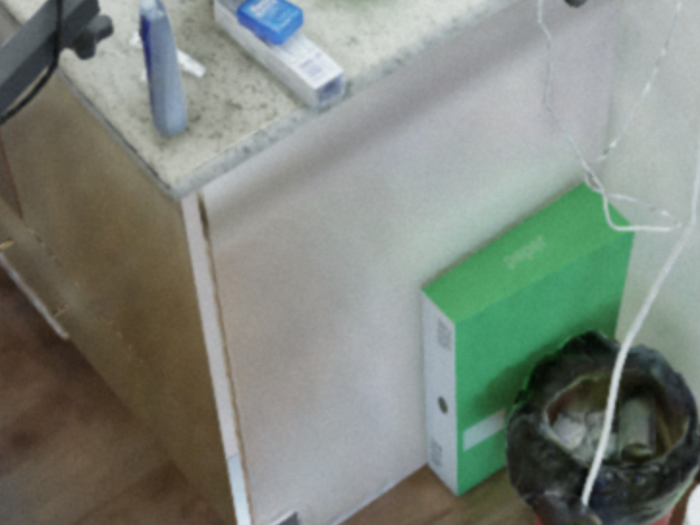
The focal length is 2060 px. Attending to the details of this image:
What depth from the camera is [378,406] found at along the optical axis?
242.3 centimetres

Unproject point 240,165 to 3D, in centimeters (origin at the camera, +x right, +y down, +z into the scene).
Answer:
(-10.1, -9.0, 190.9)

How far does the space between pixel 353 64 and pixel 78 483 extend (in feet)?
3.06

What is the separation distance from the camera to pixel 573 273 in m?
2.31

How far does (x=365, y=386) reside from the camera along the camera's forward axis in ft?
7.77

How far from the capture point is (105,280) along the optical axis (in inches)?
90.52

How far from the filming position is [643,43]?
2165 millimetres

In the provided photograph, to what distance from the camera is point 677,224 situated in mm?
2210

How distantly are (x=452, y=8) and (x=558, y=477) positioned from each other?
632 millimetres

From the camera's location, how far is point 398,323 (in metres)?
2.31

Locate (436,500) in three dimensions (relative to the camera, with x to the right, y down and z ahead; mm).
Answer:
(109, 300, 2586)

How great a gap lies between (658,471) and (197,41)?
2.498 feet

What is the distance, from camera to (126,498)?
102.52 inches

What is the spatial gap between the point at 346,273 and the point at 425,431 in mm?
445

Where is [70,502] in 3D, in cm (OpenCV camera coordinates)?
(-35.1, 30.2, 260.4)

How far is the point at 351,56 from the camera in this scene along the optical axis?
1890 mm
